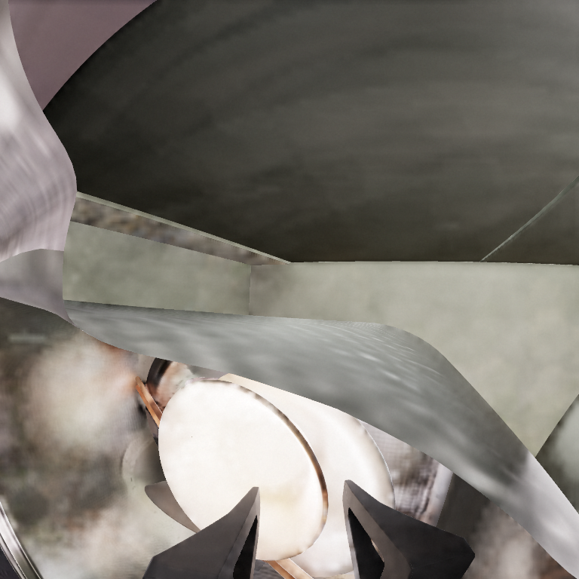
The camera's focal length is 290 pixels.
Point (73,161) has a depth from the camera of 18.1 cm.
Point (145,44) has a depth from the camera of 8.4 cm.
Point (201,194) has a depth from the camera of 28.3 cm.
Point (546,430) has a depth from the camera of 44.5 cm.
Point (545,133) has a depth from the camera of 11.2 cm.
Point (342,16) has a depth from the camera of 7.5 cm.
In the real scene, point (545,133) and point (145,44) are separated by 22.3 cm, point to point.
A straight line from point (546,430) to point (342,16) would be 82.6 cm long.
